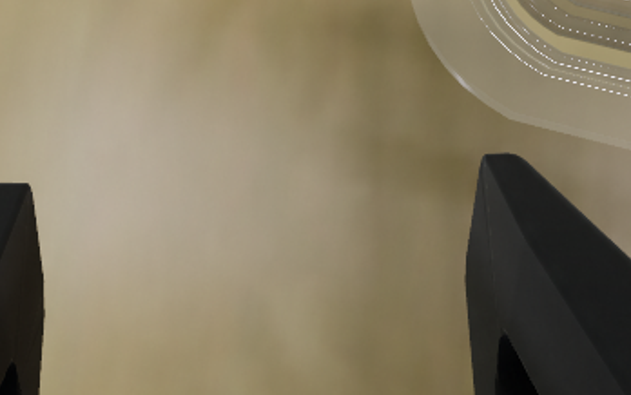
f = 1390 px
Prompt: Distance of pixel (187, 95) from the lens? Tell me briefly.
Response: Estimated at 229 mm.

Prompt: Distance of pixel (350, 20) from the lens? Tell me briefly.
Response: Estimated at 223 mm.

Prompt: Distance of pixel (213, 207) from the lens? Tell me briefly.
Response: Estimated at 230 mm.

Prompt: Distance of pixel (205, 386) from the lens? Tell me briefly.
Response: Estimated at 235 mm.

